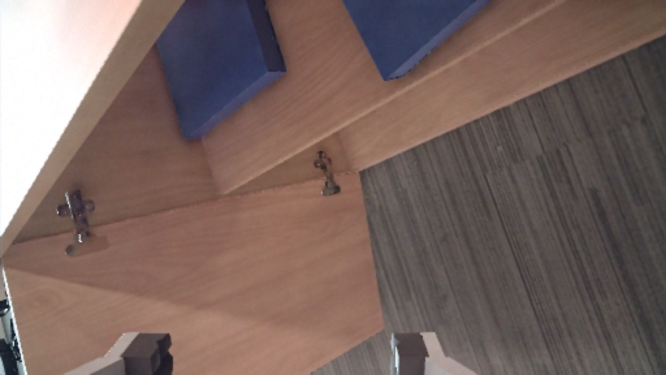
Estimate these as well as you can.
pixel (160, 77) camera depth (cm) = 95
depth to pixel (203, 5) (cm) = 81
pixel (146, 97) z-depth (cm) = 92
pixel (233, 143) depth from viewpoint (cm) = 89
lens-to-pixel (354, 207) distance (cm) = 123
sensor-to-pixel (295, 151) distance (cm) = 77
